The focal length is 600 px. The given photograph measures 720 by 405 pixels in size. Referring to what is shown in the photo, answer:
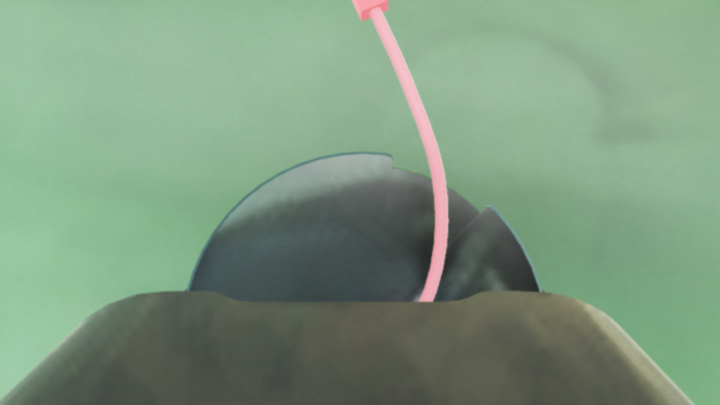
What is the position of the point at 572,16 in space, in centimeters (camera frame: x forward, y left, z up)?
(28.6, -10.1, 8.9)

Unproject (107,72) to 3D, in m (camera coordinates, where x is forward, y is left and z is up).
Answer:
(0.280, 0.118, 0.061)

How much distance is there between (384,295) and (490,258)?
0.93 inches

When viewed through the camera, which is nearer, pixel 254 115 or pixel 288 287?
pixel 288 287

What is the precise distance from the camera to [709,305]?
0.845 ft

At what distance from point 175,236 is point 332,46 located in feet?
0.372

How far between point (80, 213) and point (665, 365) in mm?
261

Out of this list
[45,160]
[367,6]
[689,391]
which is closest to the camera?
[367,6]

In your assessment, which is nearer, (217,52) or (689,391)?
(689,391)

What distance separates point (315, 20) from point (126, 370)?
10.60 inches

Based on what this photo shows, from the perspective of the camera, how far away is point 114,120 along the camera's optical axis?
275 mm

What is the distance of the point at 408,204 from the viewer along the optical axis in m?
0.128

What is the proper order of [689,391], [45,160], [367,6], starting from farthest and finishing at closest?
1. [45,160]
2. [689,391]
3. [367,6]

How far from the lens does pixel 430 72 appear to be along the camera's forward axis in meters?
0.280

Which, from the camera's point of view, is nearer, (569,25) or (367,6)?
(367,6)

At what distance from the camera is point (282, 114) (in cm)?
27.6

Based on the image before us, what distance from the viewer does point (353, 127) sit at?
0.274 meters

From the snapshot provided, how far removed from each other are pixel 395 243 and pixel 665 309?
0.603 ft

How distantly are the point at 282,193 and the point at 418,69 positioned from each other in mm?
169

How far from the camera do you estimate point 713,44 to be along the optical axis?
0.283 meters

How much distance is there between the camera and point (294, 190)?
5.07 inches

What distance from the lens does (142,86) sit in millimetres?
279

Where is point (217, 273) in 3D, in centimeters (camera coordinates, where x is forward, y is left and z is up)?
(12.5, 3.0, -1.5)
